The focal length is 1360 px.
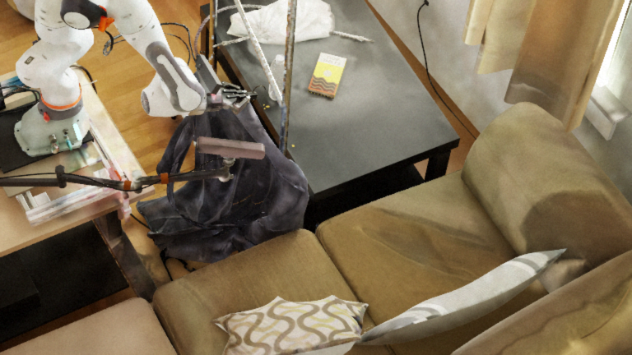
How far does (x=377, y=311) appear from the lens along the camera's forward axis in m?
4.190

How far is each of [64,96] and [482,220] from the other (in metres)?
1.406

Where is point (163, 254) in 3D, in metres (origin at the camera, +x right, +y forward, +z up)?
(-0.537, 4.801, -0.271)

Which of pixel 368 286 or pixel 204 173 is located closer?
pixel 204 173

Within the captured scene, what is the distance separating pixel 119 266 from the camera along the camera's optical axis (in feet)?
15.279

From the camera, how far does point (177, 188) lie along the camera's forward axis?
4975 millimetres

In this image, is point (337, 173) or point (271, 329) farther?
point (337, 173)

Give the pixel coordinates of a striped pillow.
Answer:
(523, 274)

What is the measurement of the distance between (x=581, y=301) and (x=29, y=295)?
1786 mm

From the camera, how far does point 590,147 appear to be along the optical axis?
457.1 centimetres

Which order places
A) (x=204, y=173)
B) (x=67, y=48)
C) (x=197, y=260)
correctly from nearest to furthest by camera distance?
(x=204, y=173)
(x=67, y=48)
(x=197, y=260)

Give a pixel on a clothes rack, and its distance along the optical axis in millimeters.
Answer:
(288, 66), 3928 millimeters

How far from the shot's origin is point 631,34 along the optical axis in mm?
4112

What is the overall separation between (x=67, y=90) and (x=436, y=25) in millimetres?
1722

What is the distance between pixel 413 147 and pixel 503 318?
27.37 inches

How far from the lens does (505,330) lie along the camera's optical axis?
3761 mm

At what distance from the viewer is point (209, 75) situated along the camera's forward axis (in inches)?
153.99

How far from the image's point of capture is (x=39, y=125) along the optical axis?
4.030 meters

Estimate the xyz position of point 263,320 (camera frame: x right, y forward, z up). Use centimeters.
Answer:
(-15.0, 392.7, -41.3)
